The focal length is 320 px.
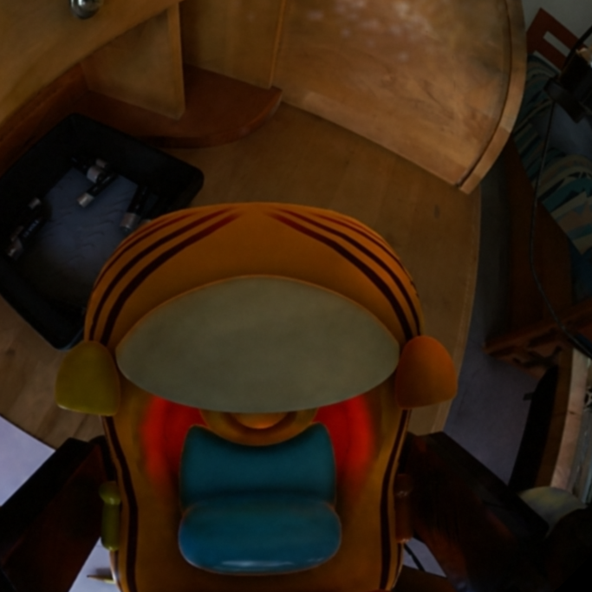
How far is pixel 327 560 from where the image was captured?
0.044 m

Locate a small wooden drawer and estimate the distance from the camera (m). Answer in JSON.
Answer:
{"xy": [16, 2], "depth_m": 0.054}

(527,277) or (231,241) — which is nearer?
(231,241)

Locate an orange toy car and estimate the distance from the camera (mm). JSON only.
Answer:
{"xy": [309, 327], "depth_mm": 46}

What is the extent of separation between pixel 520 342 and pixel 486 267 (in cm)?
46.0

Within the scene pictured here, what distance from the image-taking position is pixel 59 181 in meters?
0.243

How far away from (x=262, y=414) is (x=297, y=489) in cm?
1.9

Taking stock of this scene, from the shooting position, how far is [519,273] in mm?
1230

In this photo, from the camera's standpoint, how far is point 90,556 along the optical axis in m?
0.157

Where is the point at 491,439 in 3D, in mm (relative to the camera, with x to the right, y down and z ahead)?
(826, 615, 1092)

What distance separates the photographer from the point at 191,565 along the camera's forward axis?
0.137 ft

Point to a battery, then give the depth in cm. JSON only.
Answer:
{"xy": [146, 191], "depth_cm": 24.7}

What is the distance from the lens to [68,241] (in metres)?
0.229

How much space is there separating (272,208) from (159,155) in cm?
20.2

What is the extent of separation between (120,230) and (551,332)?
1242mm

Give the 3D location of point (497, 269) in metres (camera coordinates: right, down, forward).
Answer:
(0.991, -0.086, 1.367)

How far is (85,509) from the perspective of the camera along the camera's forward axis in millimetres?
43

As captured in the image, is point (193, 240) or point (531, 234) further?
point (531, 234)

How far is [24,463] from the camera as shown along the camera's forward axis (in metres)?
0.166

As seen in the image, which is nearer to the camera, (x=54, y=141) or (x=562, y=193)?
(x=54, y=141)
